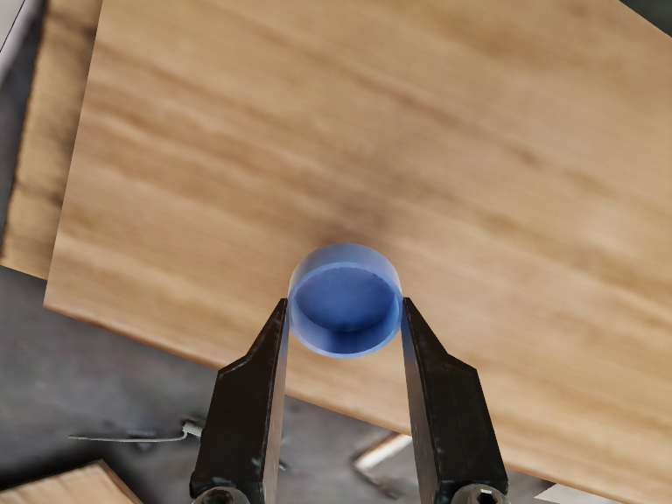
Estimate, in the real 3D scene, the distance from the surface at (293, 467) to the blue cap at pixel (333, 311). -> about 5.9 inches
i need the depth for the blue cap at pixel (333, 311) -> about 6.2 inches
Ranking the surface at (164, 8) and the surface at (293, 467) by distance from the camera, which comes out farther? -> the surface at (293, 467)
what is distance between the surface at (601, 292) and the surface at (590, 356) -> about 1.1 inches
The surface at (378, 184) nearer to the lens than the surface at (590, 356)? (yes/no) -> yes
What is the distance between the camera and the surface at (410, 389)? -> about 5.1 inches
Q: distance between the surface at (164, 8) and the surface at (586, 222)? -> about 5.3 inches
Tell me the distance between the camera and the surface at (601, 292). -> about 7.3 inches
